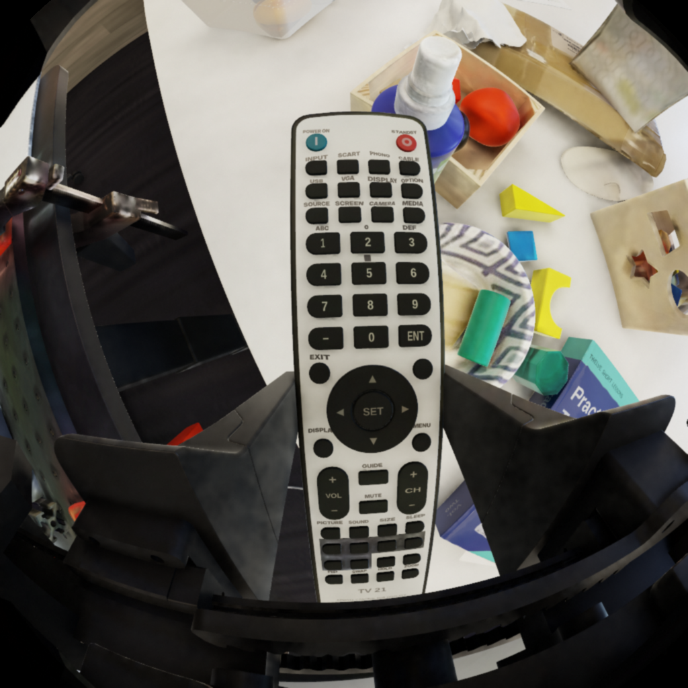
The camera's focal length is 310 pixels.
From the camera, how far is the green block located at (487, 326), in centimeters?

Estimated at 23.6 centimeters.

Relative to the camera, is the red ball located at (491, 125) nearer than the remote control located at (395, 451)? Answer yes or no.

no

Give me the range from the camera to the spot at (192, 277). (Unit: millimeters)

It's roughly 1032 millimeters from the lens.

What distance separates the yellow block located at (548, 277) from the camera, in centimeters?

Around 23.5 centimeters.

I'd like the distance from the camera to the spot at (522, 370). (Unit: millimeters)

246 millimeters from the camera.

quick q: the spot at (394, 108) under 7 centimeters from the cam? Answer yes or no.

no

